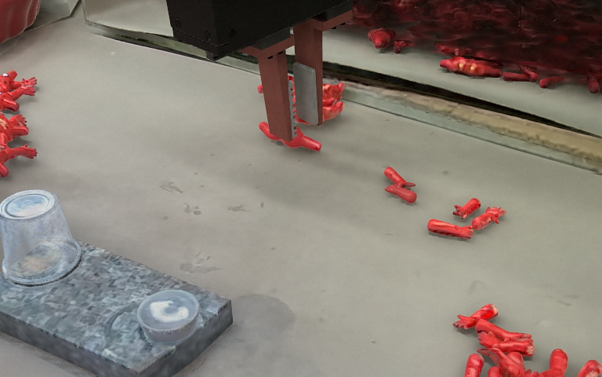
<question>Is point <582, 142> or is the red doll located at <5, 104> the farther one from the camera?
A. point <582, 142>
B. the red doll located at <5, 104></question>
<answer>B</answer>
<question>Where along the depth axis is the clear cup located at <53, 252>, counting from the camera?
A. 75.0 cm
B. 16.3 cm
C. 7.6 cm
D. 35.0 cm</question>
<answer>D</answer>
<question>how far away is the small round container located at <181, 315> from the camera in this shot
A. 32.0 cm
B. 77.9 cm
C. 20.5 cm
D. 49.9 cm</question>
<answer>A</answer>
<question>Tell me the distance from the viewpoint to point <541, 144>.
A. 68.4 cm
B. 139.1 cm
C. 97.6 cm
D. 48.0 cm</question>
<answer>D</answer>
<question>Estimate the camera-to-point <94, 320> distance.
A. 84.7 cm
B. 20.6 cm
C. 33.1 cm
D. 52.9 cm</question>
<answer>C</answer>
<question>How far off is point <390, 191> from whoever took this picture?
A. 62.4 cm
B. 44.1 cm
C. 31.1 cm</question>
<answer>B</answer>
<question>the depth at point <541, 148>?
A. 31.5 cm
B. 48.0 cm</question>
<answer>B</answer>
